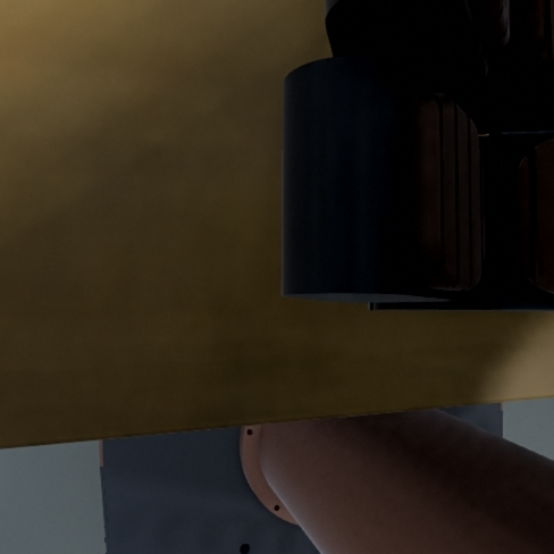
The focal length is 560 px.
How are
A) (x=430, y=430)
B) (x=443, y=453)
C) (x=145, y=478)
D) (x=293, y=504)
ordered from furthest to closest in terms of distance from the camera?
(x=145, y=478) → (x=293, y=504) → (x=430, y=430) → (x=443, y=453)

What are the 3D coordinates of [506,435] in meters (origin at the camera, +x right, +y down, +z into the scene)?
(0.424, 0.293, 1.033)

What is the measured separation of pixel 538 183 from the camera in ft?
0.20

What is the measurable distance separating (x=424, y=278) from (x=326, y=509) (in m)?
0.40

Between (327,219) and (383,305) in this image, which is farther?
(383,305)

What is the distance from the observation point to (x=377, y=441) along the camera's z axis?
40.1 centimetres

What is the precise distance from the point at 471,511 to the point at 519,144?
28.0cm

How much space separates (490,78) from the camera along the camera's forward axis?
66 millimetres

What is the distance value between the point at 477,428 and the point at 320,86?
39.5cm

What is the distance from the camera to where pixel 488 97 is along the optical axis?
2.61 inches

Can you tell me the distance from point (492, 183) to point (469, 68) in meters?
0.02

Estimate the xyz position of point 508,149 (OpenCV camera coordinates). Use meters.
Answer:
(0.027, -0.015, 0.066)

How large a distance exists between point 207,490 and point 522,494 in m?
0.36

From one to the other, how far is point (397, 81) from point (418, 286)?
18 mm

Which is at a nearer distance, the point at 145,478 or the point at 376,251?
the point at 376,251

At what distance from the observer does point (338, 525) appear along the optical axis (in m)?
0.39

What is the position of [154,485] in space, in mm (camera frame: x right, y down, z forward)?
(-123, 210, 556)

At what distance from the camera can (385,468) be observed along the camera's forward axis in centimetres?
37.0

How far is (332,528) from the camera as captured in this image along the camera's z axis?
0.40 m

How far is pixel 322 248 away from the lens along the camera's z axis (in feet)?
0.15

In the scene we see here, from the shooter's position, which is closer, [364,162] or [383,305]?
[364,162]

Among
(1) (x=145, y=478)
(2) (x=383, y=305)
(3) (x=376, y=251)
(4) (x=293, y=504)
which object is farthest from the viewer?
(1) (x=145, y=478)

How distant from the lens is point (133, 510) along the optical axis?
550mm
